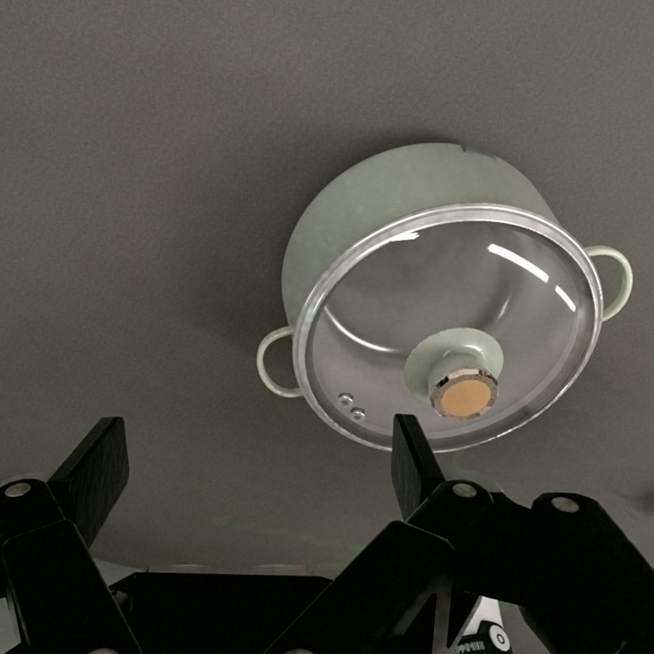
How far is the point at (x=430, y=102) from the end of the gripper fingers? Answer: 14.7 inches
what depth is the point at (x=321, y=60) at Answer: 16.5 inches
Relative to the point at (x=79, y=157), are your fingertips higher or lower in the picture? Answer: lower
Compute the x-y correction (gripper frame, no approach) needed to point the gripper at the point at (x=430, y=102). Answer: 4.6 inches to the right / 5.4 inches up
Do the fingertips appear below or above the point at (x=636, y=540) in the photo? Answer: above
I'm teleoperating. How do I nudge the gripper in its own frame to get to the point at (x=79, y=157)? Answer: 7.1 inches to the left / 3.7 inches up / 12.9 inches forward
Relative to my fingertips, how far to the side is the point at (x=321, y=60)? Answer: 1.0 inches to the right
